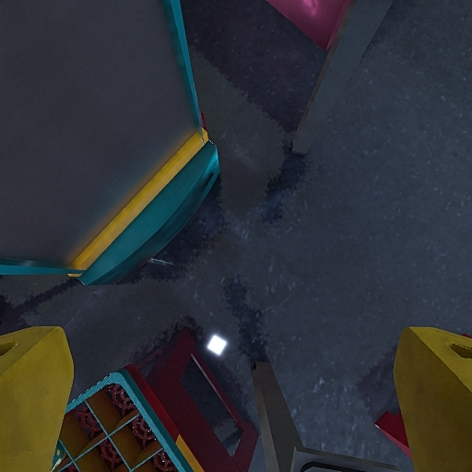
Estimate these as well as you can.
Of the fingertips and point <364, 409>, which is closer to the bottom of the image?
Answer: Point <364, 409>
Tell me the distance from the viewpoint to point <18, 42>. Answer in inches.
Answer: 16.2 inches
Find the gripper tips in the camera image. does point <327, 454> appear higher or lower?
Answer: Lower
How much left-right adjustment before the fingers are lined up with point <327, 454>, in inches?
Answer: Right by 2.7 inches
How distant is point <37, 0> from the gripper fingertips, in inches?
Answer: 15.9 inches
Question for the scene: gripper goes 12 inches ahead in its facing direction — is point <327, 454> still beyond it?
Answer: No
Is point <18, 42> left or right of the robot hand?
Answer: Left
